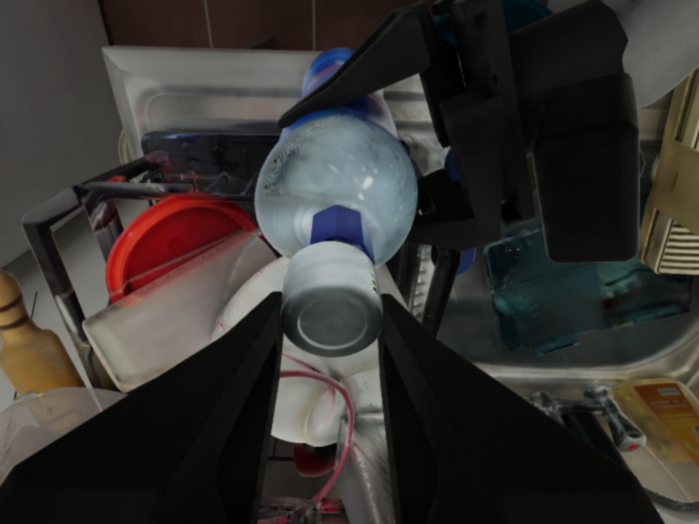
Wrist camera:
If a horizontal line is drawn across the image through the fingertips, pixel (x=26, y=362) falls below it.
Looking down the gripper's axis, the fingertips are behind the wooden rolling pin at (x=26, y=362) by 10.8 centimetres.
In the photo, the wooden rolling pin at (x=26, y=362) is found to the left of the gripper.
